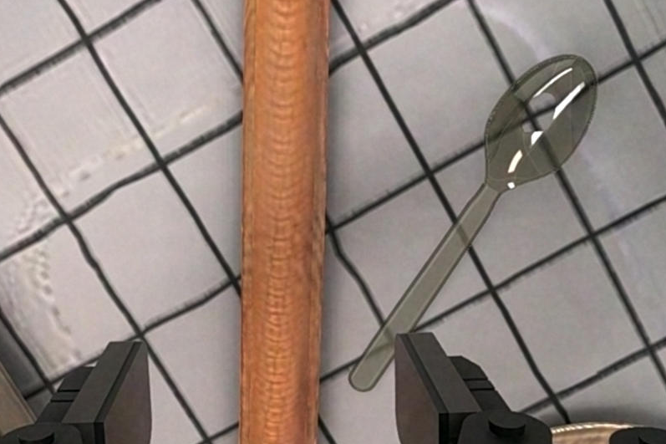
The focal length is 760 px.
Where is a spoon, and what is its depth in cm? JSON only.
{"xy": [571, 116], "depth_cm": 25.0}
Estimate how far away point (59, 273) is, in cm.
26.3
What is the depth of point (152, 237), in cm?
26.1
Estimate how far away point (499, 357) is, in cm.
26.9
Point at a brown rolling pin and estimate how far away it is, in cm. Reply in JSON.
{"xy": [295, 61], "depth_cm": 22.6}
